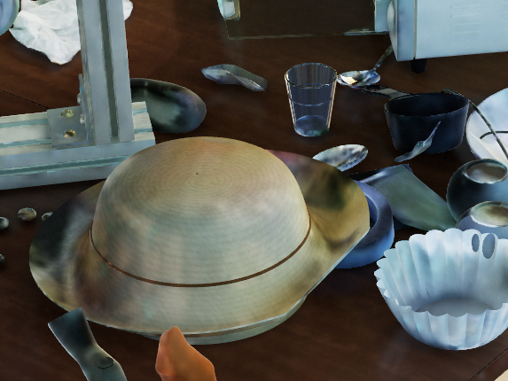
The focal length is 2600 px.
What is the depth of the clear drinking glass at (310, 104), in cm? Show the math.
Actual span ≈ 7.5 cm
Edges: (310, 63), (310, 137)
Span in the image = 137 - 63 = 74 px
Distance from the camera = focal length × actual span / span in the image = 2600 × 7.5 / 74 = 263.5 cm
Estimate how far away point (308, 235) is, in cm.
233.2
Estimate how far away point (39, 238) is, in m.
2.399
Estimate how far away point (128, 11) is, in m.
2.839
